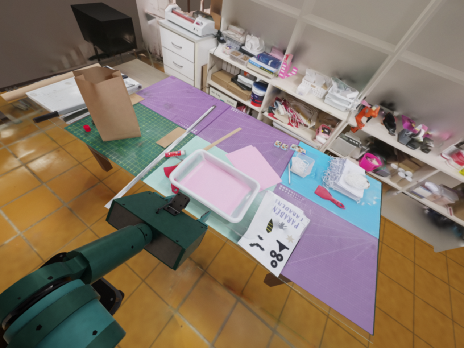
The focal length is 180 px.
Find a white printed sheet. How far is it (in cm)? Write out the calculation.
Pixel: (274, 252)
Endpoints: (251, 221), (295, 246)
Apparent size = sqrt((295 - 251)**2 + (246 - 221)**2) = 51 px
True size ~ 23.8 cm
Distance = focal length * true size / apparent size = 180 * 23.8 / 51 = 84.0 cm
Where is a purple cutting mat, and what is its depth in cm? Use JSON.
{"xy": [182, 98], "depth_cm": 140.6}
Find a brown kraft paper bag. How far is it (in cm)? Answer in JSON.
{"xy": [106, 101], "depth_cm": 84.6}
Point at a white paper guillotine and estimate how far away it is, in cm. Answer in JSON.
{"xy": [67, 102], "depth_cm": 112.0}
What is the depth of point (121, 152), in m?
1.026
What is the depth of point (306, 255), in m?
0.866
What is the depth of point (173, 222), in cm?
32.2
